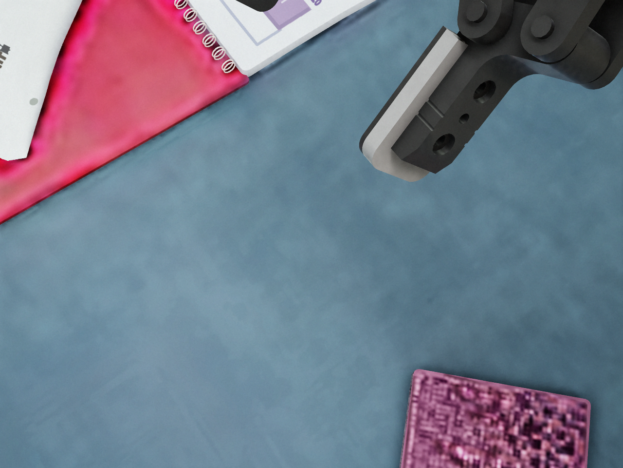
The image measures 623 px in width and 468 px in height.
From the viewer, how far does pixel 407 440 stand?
0.471 metres

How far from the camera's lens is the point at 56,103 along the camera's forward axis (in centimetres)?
53.3

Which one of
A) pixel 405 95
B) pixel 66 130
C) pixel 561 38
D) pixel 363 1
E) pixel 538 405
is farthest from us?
pixel 363 1

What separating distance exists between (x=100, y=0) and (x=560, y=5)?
1.327 feet

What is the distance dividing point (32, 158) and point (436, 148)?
336mm

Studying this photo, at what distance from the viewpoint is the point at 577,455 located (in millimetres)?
472

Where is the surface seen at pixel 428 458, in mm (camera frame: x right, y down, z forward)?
(57, 109, 468)

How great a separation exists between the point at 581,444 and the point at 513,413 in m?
0.036

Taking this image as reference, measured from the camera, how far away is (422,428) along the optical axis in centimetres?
47.3

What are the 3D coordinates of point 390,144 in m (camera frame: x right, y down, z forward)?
(0.019, -0.022, 0.237)

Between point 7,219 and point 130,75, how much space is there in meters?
0.106

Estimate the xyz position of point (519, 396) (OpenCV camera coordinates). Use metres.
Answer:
(0.104, 0.081, 0.482)

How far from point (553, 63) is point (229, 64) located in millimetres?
347

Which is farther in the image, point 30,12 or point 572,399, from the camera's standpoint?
point 30,12

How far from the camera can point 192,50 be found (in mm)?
550

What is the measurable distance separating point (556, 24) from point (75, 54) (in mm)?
392

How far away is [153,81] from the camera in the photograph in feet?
1.777

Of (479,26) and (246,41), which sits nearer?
(479,26)

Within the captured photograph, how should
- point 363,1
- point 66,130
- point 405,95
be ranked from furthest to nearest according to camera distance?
1. point 363,1
2. point 66,130
3. point 405,95

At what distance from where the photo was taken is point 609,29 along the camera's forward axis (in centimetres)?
21.9

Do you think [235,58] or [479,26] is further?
[235,58]

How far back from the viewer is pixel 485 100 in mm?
233

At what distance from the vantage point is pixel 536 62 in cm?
21.4
